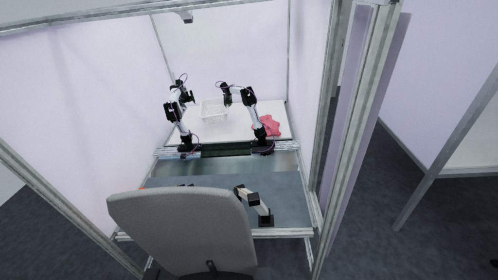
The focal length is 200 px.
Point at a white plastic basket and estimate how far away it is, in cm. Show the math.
Position in the image: (204, 115)
Endpoints: (198, 113), (229, 108)
Size in pixels = sqrt((229 - 198)**2 + (113 - 108)**2) = 31 px
True size ~ 27.0 cm
Distance = focal length * true size / size in pixels = 200 * 27.0 / 31 = 174.2 cm
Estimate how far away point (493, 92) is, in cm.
95.5
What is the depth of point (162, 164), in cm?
165.1
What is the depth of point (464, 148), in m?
1.441
